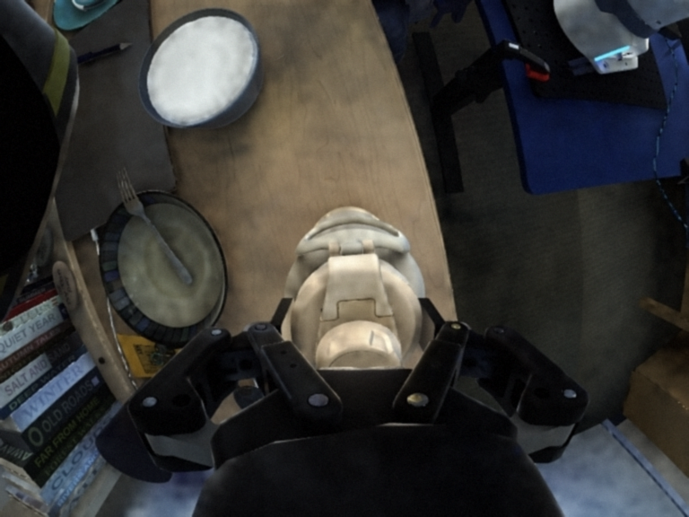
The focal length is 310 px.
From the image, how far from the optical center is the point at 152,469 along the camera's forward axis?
0.937ft

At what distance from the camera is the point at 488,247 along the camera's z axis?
1.176 meters

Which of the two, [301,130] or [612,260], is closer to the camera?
[301,130]

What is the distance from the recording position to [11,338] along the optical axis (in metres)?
0.245

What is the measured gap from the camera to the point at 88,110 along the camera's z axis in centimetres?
31.0

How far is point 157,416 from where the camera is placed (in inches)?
2.55

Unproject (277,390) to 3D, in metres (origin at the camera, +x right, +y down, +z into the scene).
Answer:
(-0.020, 0.040, 0.085)

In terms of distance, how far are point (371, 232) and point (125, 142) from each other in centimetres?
39.1

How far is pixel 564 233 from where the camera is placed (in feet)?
3.840

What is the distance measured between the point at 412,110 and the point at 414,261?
3.464 ft

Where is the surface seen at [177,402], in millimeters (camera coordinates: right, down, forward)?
(-49, 42, 74)

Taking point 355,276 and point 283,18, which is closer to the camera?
point 355,276

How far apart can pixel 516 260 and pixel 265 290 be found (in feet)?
3.842

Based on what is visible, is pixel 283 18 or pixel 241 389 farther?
pixel 241 389

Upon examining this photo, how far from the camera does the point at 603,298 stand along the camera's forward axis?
1260 mm

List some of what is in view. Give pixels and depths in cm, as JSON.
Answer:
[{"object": "winter book", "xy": [79, 367], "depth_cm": 36.5}, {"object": "round container", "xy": [206, 64], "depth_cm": 26.7}, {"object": "deep water book", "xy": [56, 371], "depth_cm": 31.4}, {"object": "silver utensil", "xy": [136, 205], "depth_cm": 30.7}, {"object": "quiet year book", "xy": [49, 320], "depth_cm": 33.5}]

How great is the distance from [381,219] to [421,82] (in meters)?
0.938

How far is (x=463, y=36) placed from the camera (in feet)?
3.189
